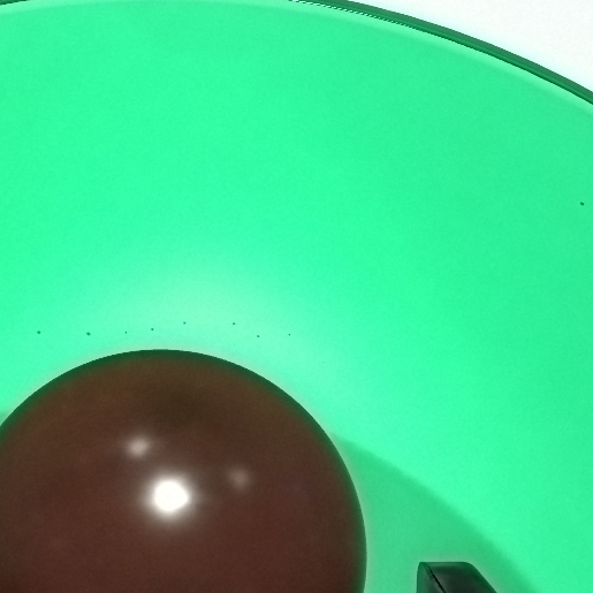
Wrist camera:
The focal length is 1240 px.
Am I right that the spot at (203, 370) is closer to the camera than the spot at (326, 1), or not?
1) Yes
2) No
2

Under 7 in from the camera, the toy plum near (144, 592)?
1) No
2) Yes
2

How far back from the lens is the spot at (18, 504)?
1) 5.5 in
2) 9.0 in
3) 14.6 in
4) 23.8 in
1

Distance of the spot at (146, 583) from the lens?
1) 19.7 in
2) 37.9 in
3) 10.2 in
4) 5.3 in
4

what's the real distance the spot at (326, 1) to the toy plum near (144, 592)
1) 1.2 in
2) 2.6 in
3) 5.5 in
2

